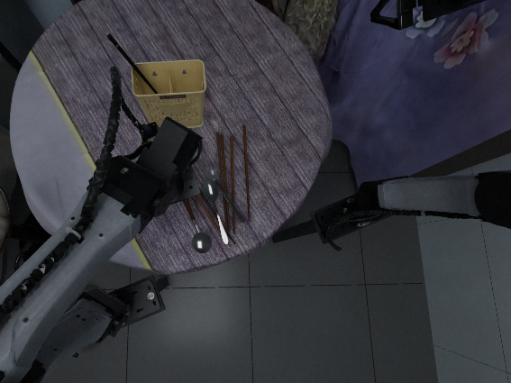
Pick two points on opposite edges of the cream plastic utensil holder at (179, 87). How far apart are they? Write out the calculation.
True size ≈ 14.2 cm
Opposite edges: (133, 93), (204, 93)
Size in the image = 204 - 133 = 71 px
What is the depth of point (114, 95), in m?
0.26
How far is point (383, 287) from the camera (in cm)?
143.0
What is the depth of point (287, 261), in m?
1.43
